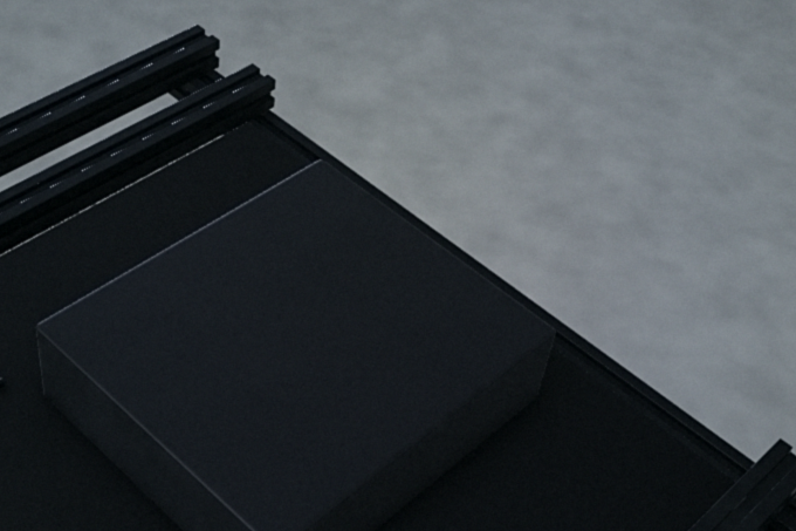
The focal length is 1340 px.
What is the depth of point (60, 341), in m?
0.857
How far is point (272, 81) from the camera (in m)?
1.139
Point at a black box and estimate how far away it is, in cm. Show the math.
Location: (246, 353)
Endpoints: (136, 485), (433, 241)
Span in the image = √((433 − 136)² + (485 − 241)²) = 384 px
Real span ≈ 26.7 cm
Depth = focal length × real span ÷ span in the image = 1340 × 26.7 ÷ 384 = 93.2 cm
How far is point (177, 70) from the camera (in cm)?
116.2
